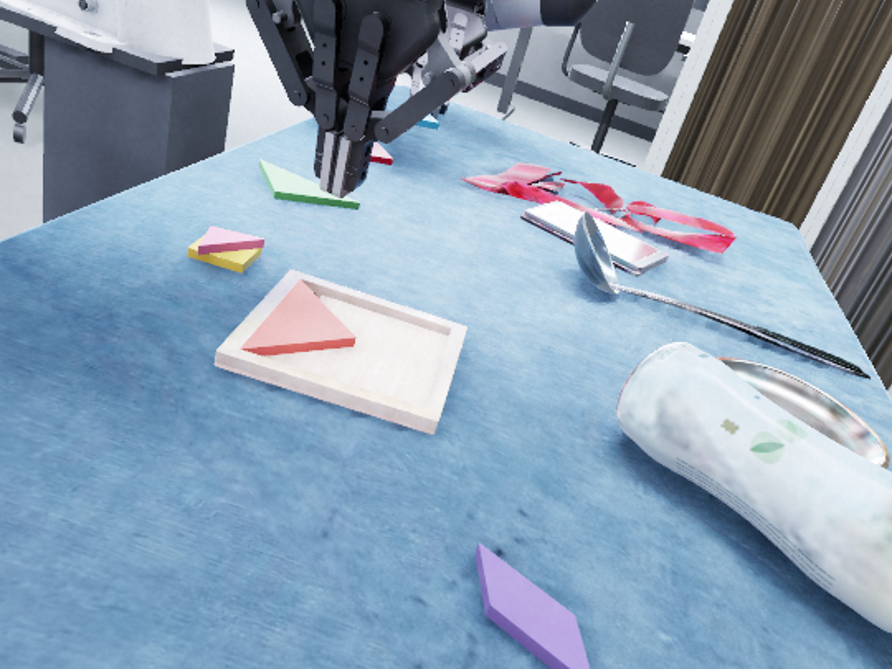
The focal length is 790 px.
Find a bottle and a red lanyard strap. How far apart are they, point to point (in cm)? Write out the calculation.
Bottle: at (737, 451), depth ≈ 39.6 cm
Red lanyard strap: at (613, 202), depth ≈ 86.8 cm
Gap across the image ≈ 24.8 cm
Depth gap = 86.8 - 39.6 = 47.2 cm
Total distance = √(gap across the image² + depth gap²) = √(24.8² + 47.2²) = 53.3 cm
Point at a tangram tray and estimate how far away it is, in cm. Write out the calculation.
Position in the image: (405, 372)
Edges: (248, 316), (450, 380)
Span in pixels = √((450 - 248)² + (380 - 316)²) = 212 px
Actual span ≈ 11.5 cm
Distance = focal length · actual span / span in pixels = 790 · 11.5 / 212 = 42.9 cm
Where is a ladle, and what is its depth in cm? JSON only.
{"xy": [585, 243], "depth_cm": 61.6}
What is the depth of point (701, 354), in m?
0.43
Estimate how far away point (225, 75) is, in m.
0.91
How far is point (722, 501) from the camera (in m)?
0.42
